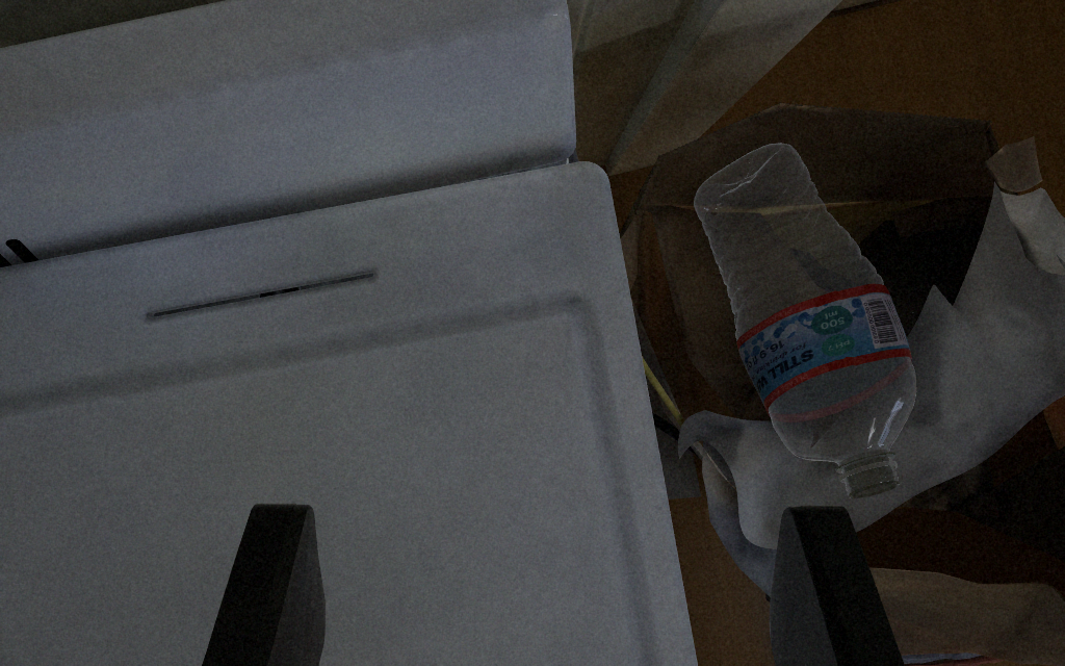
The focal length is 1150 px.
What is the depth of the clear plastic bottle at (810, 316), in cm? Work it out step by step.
Actual size ≈ 19.0 cm
Opposite edges: (736, 160), (892, 489)
Apparent size = sqrt((892 - 736)^2 + (489 - 160)^2) = 364 px
Depth = focal length * actual size / apparent size = 1150 * 19.0 / 364 = 60.0 cm
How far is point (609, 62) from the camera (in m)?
0.795
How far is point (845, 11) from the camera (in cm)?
140.8
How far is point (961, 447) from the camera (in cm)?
60.6
